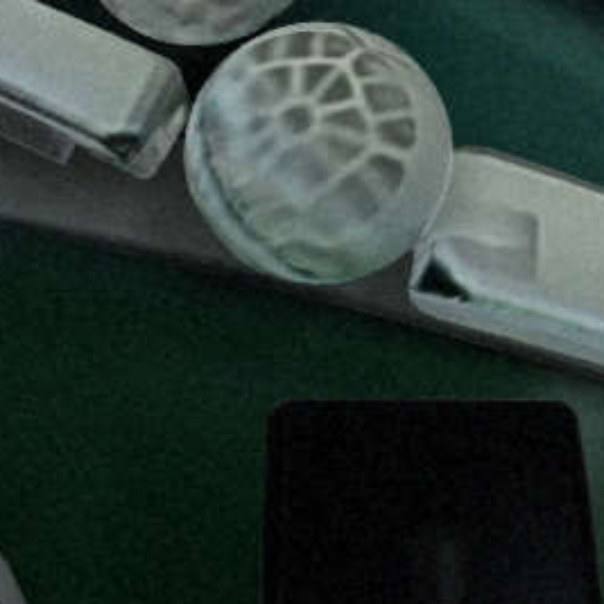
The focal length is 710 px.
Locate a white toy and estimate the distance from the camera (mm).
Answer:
[73, 96], 164 mm

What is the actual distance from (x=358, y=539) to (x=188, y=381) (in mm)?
129

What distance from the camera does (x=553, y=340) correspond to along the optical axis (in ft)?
0.559

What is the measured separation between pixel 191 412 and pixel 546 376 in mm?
103

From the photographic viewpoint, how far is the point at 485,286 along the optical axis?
0.514 feet

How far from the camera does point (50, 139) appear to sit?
0.579 ft

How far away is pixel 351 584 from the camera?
0.075 meters

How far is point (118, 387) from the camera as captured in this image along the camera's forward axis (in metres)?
0.202

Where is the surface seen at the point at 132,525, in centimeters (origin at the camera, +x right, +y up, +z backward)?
(-5.1, -6.5, -19.9)

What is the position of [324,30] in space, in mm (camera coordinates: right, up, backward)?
(4, 60, -150)

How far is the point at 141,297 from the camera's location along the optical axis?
0.667 ft

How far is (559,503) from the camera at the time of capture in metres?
0.080

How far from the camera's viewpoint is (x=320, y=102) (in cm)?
13.9
